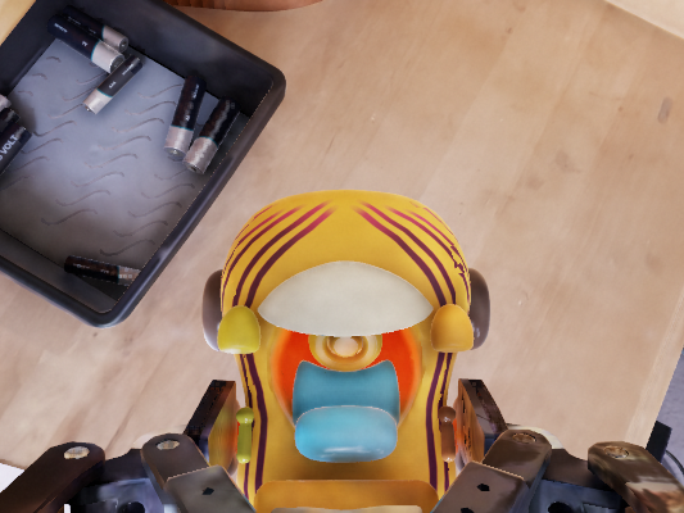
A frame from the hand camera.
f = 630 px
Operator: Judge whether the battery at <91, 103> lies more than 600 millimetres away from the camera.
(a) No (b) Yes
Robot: a
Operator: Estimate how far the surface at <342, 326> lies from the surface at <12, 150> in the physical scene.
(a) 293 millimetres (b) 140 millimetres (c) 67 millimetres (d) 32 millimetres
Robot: a
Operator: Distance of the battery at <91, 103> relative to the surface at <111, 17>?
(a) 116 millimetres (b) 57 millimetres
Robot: b
